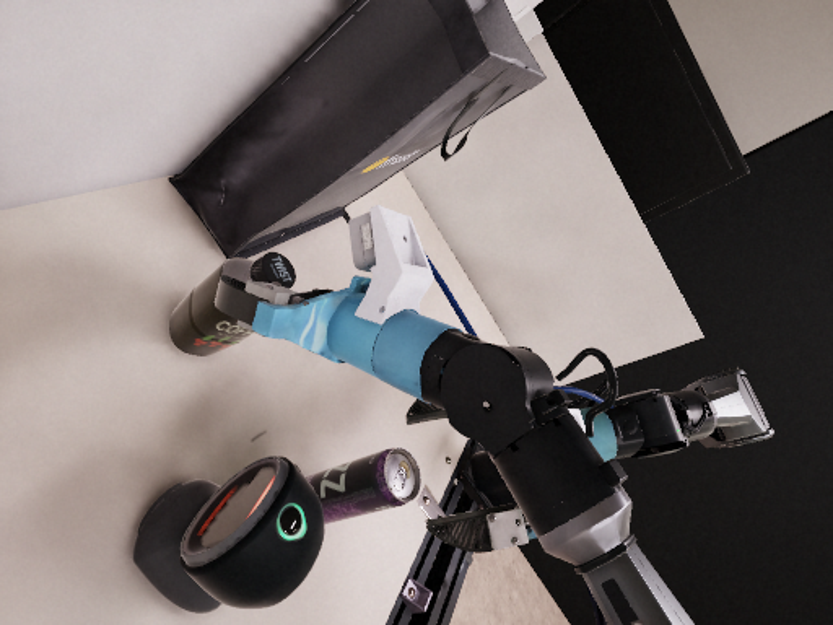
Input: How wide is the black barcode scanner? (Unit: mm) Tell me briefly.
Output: 159 mm, roughly.
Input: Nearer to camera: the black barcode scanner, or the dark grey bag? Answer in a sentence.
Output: The black barcode scanner is closest.
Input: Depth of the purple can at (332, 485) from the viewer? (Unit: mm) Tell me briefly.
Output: Roughly 504 mm.
